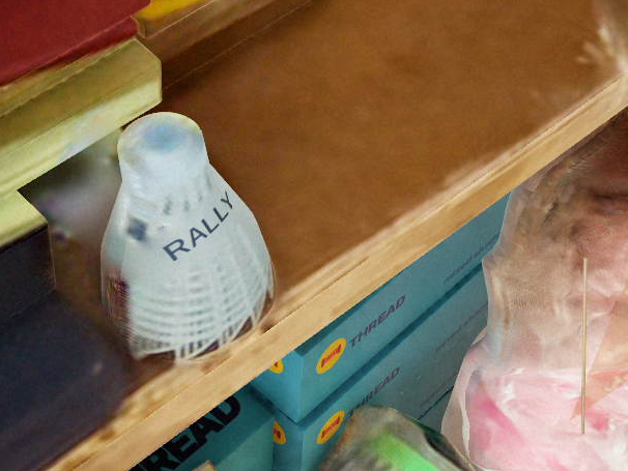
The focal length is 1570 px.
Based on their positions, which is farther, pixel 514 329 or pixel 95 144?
pixel 514 329

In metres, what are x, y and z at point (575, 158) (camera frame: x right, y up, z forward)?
(0.106, 0.031, 0.639)

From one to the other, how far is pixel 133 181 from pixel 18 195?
44mm

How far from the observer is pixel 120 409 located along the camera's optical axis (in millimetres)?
419

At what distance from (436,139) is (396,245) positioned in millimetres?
41

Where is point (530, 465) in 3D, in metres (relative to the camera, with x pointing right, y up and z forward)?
(0.112, -0.120, 0.818)

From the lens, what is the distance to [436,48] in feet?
1.665

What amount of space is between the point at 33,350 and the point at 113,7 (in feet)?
0.314

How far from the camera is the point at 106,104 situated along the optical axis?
1.398ft

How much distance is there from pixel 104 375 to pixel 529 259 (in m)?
0.292

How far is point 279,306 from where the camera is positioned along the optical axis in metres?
0.442

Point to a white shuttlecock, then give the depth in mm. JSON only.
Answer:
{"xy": [171, 301], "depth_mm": 414}

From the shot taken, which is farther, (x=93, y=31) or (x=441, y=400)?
(x=441, y=400)

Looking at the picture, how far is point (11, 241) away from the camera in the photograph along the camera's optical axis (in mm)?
413

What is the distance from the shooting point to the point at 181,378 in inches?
16.78

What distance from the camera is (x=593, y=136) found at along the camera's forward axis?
631 millimetres

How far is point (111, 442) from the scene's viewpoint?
1.359 ft

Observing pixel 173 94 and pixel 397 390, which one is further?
pixel 397 390
